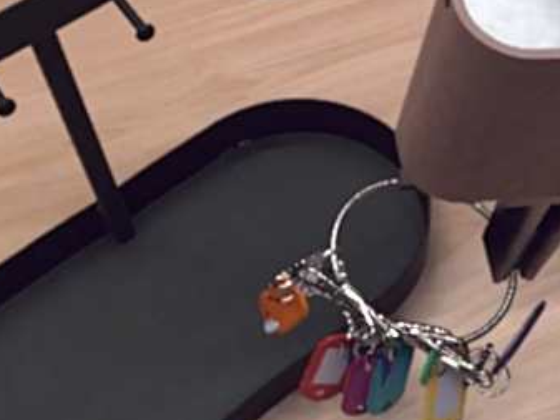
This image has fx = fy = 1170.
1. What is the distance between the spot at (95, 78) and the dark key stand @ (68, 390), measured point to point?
About 21.9 cm
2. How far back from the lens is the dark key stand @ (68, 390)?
About 62.2 cm
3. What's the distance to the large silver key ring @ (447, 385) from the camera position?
About 51.6 cm
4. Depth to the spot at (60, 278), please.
About 66.3 cm
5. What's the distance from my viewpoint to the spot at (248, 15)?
About 76.8 cm
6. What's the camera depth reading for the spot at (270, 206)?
About 67.6 cm
